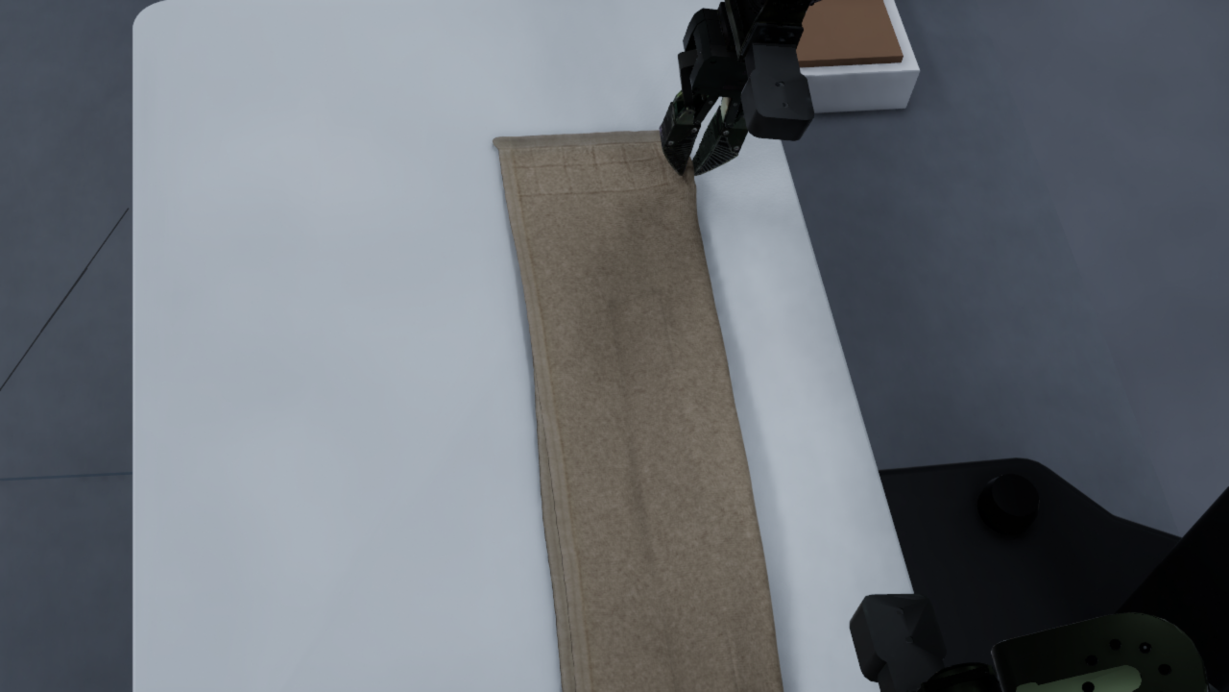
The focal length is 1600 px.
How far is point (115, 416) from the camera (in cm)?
217.8
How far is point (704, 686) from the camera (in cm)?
120.1
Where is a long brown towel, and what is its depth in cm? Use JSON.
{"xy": [632, 223], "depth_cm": 145.0}
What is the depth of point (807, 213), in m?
2.53
